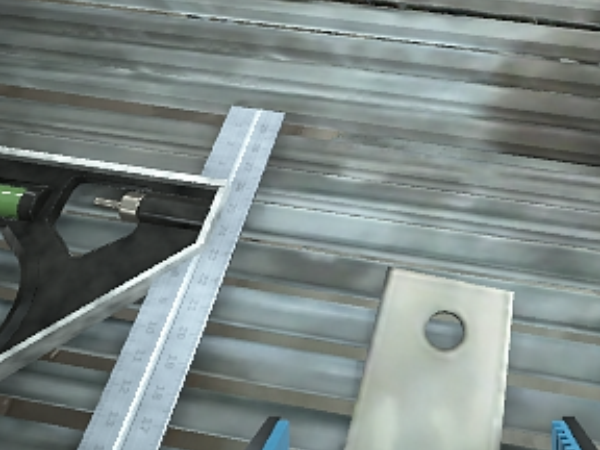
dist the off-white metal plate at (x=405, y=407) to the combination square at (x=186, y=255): 4 in
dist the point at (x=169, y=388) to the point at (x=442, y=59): 7 in
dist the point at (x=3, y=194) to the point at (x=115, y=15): 5 in
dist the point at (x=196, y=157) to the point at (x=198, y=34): 3 in
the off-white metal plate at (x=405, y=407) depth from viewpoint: 8 in
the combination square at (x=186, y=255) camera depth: 9 in
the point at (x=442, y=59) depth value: 10 in
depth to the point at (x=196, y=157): 10 in
